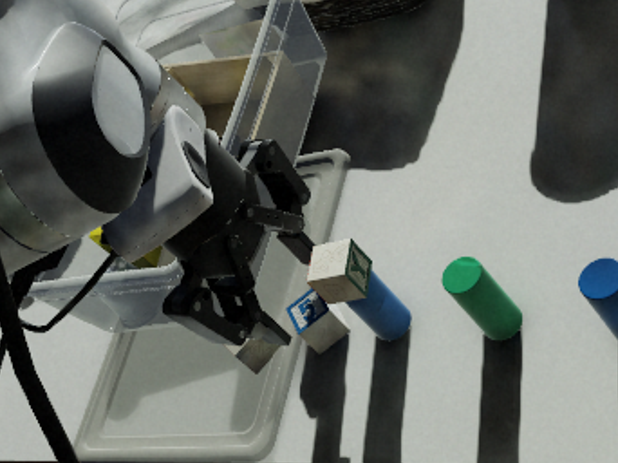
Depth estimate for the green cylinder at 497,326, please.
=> 0.824 m
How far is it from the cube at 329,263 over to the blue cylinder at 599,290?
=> 0.184 m
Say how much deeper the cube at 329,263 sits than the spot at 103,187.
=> 0.209 m
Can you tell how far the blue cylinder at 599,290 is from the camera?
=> 0.740 m
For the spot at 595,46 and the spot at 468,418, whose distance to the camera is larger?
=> the spot at 595,46
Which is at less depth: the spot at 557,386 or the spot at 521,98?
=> the spot at 557,386
